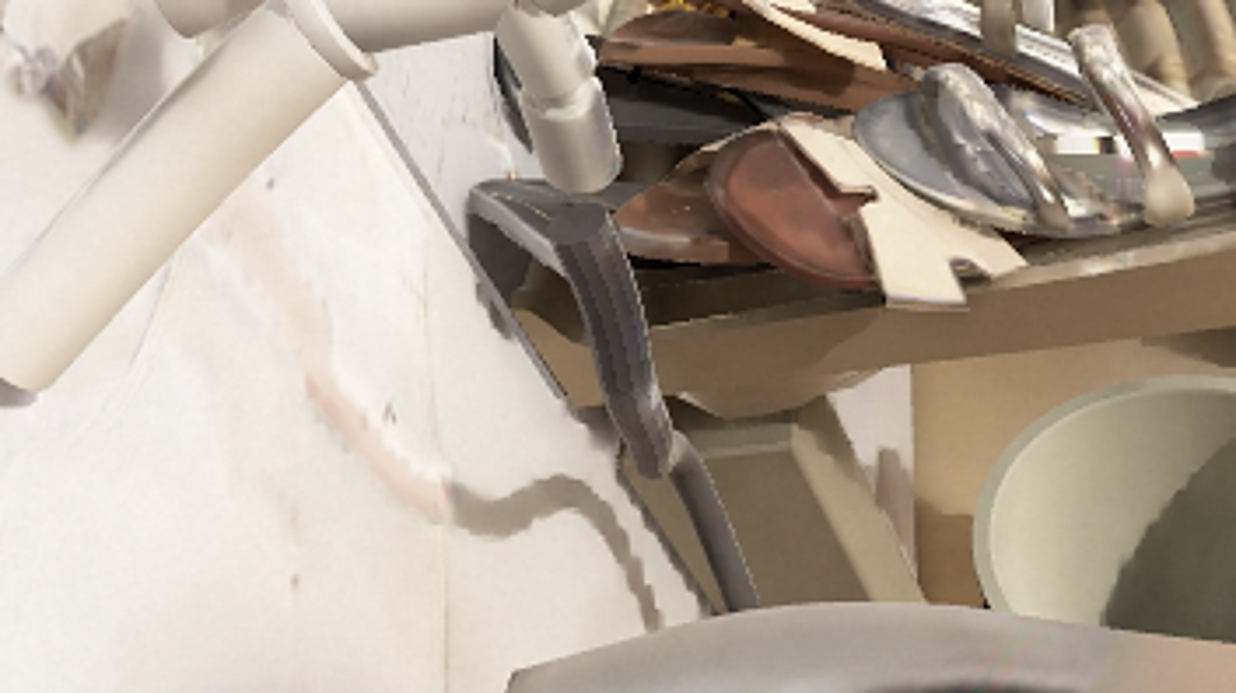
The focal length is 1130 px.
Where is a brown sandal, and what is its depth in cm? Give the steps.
Location: (786, 208)
Edges: (728, 140), (959, 279)
Size in the image = √((959 − 728)² + (279 − 140)²) = 270 px
Actual size ≈ 11.7 cm
Distance from the camera = focal length × actual size ÷ size in the image = 1130 × 11.7 ÷ 270 = 49.0 cm
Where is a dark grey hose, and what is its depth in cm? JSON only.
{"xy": [635, 414], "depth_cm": 37.3}
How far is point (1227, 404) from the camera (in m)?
1.004
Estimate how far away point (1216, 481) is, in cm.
105.2
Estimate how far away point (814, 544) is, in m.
0.668
